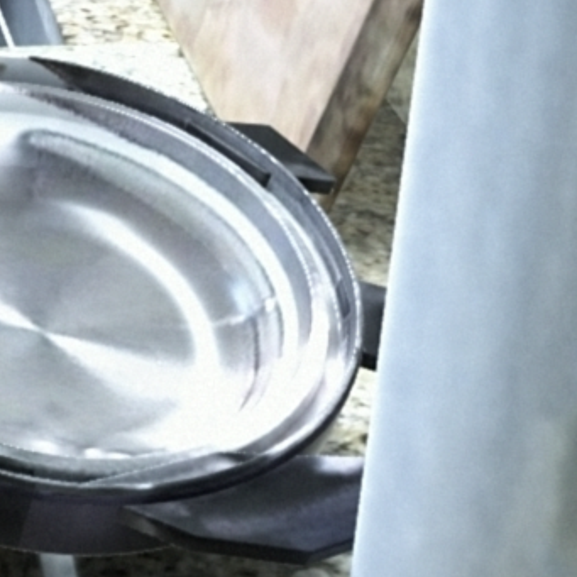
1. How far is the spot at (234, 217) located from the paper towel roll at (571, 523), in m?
0.262 m
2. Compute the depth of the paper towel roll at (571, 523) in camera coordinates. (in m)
0.385 m
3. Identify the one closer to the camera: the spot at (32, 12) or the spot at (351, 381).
The spot at (351, 381)
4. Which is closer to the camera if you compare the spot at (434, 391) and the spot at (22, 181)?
The spot at (434, 391)
